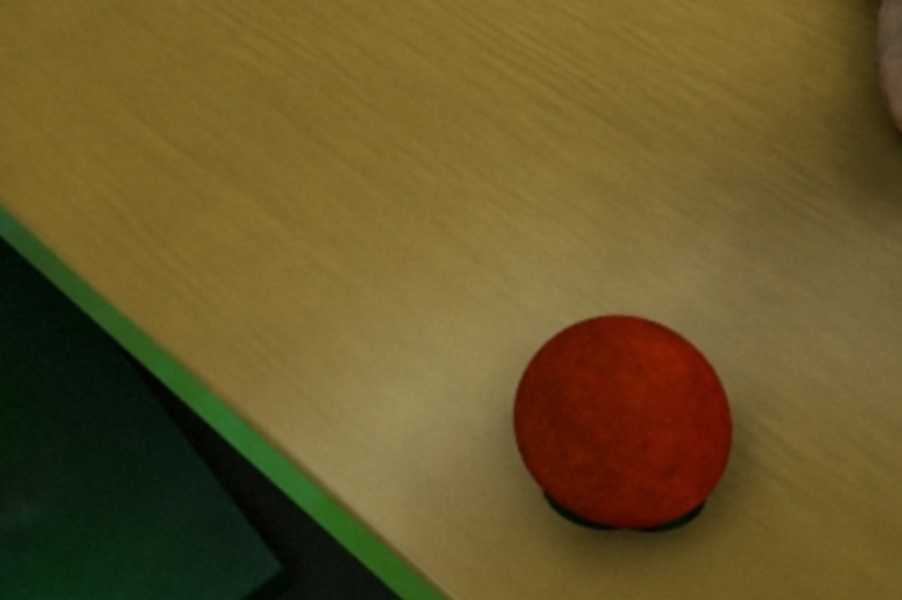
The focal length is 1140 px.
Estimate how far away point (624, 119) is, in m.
0.334
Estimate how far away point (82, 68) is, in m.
0.375
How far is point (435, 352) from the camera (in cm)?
29.2
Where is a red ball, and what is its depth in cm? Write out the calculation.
Location: (635, 454)
Edge pixels: (513, 423), (731, 423)
Apparent size = 731 - 513 = 218 px
Real size ≈ 4.6 cm
Distance from the camera = focal length * real size / apparent size = 1140 * 4.6 / 218 = 24.1 cm
